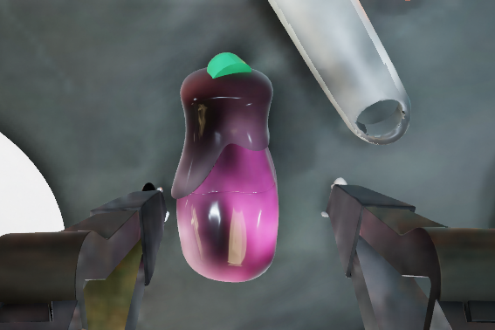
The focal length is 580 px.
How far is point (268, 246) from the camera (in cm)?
18.7
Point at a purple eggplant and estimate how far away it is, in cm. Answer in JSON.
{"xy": [226, 125], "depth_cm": 17.2}
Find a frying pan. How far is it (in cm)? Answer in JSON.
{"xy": [340, 63], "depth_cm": 14.5}
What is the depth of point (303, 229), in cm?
21.9
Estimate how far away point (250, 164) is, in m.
0.177
